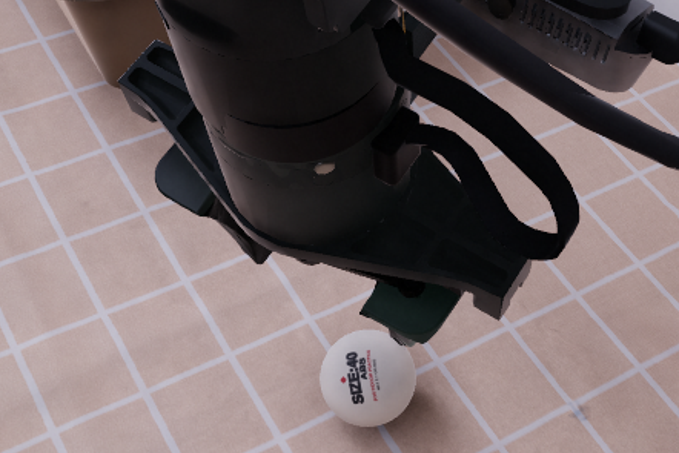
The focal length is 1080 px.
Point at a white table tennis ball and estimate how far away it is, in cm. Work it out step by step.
Pixel: (357, 373)
Edge pixels: (319, 378), (415, 378)
Apparent size = 415 - 319 = 96 px
Actual size ≈ 3.9 cm
Depth = focal length · actual size / apparent size = 1080 · 3.9 / 96 = 43.9 cm
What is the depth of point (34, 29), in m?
0.609
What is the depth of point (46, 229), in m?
0.515
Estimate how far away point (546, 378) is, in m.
0.487
